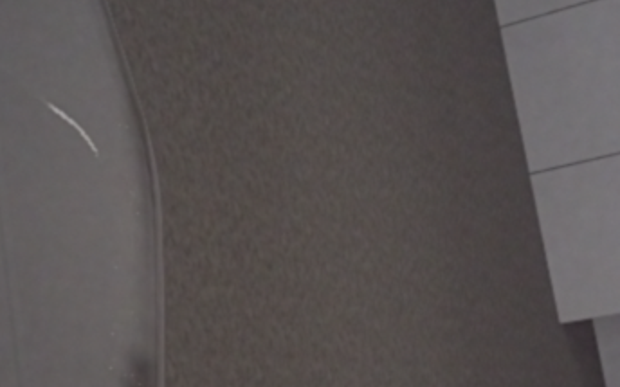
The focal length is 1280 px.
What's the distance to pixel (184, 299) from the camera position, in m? It's about 1.86 metres away.
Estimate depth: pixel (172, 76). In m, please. Pixel (172, 76) sits about 1.97 metres away.
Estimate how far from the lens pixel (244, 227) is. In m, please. It's about 2.08 metres away.
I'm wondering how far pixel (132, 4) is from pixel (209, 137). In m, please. Roughly 0.26 metres in a straight line.
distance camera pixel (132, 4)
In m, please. 1.91 metres or so.
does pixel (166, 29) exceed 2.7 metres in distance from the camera no
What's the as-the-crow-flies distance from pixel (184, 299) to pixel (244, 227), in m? 0.26 metres or so.
